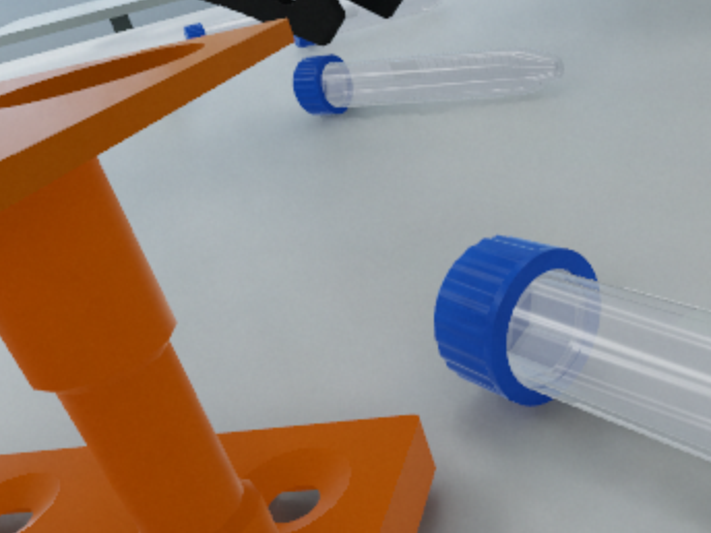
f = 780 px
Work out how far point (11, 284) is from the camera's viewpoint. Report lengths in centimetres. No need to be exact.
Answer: 5
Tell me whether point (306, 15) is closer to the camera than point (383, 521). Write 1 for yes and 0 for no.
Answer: 0
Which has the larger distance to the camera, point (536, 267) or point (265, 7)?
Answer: point (265, 7)
